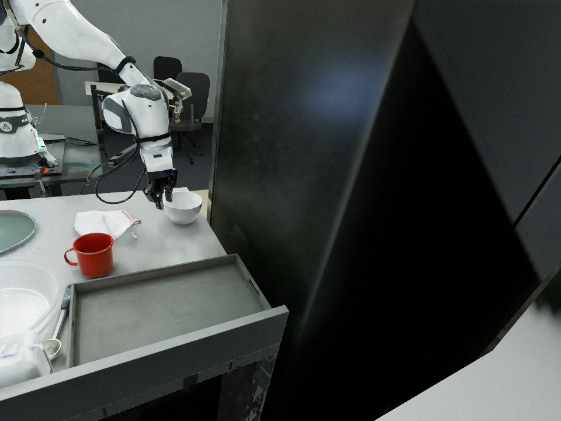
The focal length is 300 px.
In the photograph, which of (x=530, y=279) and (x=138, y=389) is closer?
(x=138, y=389)

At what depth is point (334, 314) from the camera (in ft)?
2.386

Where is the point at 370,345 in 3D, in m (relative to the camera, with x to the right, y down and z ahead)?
(0.277, 0.425, 0.955)

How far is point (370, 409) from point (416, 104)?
138.5 centimetres

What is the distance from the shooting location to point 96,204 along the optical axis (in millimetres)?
984

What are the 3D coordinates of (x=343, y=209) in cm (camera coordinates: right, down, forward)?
(11.1, -0.1, 54.2)

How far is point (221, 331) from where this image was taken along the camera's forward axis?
1.752ft

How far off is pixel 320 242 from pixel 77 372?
0.465m

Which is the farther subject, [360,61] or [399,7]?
[360,61]

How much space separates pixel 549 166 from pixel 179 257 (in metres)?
1.066

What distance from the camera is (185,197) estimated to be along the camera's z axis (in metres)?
1.033

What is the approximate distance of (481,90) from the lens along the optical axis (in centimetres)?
55.7

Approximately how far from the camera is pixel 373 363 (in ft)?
3.469

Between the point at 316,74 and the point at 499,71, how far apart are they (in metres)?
0.315

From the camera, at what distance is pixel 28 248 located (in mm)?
746

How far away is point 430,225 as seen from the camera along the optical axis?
72.9 cm

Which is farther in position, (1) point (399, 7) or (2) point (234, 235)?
(2) point (234, 235)
